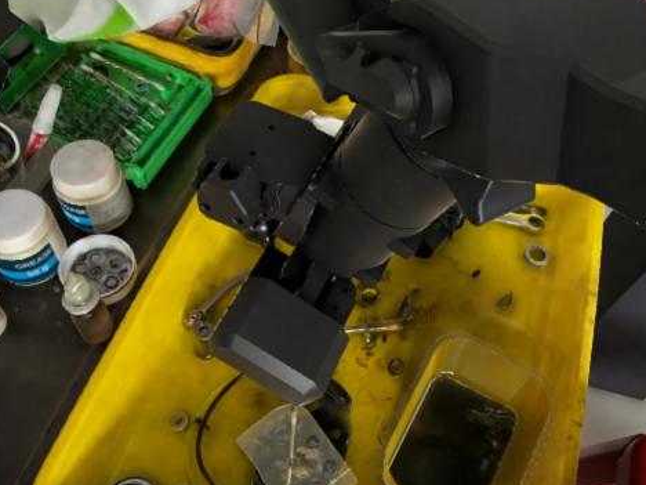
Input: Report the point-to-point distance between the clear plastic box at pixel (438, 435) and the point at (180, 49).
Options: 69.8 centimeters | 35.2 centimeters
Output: 35.2 centimeters
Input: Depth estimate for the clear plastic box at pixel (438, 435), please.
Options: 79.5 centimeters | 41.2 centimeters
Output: 41.2 centimeters
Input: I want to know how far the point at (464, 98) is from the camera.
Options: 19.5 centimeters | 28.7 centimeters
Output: 19.5 centimeters
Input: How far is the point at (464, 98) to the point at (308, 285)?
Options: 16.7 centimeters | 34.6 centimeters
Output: 16.7 centimeters
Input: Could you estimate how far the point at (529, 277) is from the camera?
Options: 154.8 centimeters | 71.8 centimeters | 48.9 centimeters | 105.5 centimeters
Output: 48.9 centimeters
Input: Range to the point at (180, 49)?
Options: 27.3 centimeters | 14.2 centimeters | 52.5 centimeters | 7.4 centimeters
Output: 52.5 centimeters
